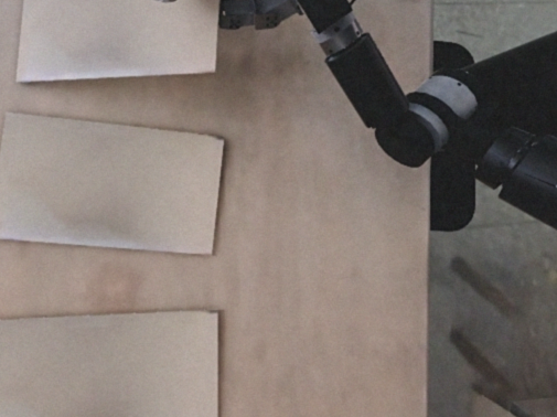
Which object lies further away from the lens, pixel column 434, row 212 or the cardboard sheet located at column 161, row 192?
pixel column 434, row 212
Out of pixel column 480, row 95 and pixel column 36, row 407, which one is the farther away?
pixel column 36, row 407
Does pixel column 211, row 209 appear closer to the camera than pixel column 446, row 76 in this picture? True or false?
false
Could you estimate how far pixel column 38, row 184 is from the camera in inches? A rough figure will do. Number only.
17
So how far away from us is pixel column 191, row 366 in this picture in inches? A rough figure will do. Number only.
20
Estimate how far the cardboard sheet located at column 161, row 192 lies from pixel column 434, row 212 in the physical scene. Answer in inches. A rough figure will do. Number only.
33
Could you work out the distance between pixel column 36, row 407 and pixel column 446, row 76 in inches? A rough figure will do. Number only.
26
